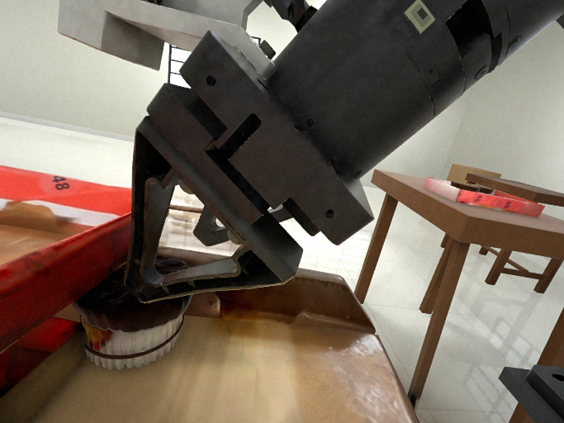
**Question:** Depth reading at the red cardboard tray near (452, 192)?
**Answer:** 86 cm.

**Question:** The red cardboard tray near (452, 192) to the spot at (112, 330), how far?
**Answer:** 97 cm.

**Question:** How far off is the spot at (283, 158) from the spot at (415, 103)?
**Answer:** 5 cm.

